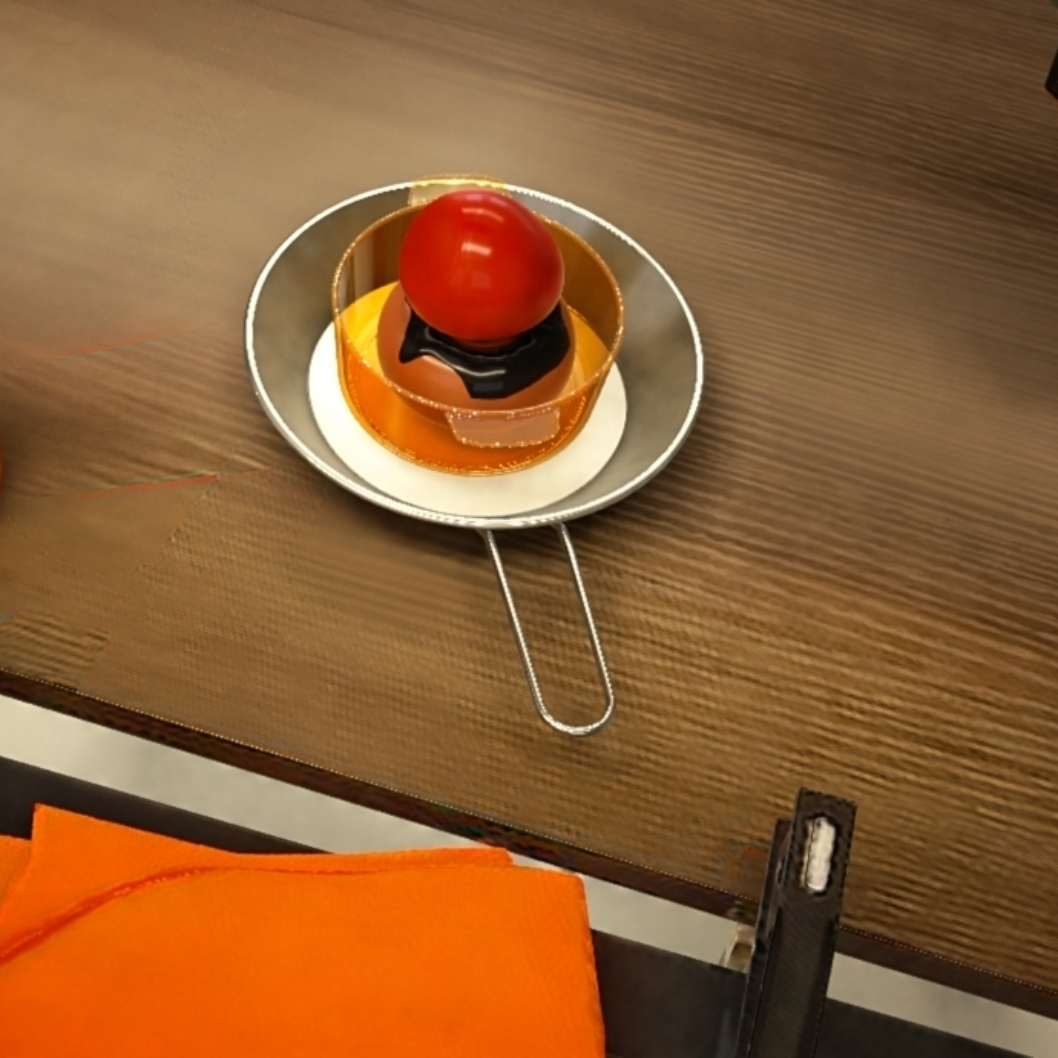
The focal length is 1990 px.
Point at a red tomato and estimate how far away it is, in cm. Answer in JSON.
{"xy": [494, 278], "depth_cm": 54.4}
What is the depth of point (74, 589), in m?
0.55
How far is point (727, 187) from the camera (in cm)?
67.5
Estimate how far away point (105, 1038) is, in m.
0.43
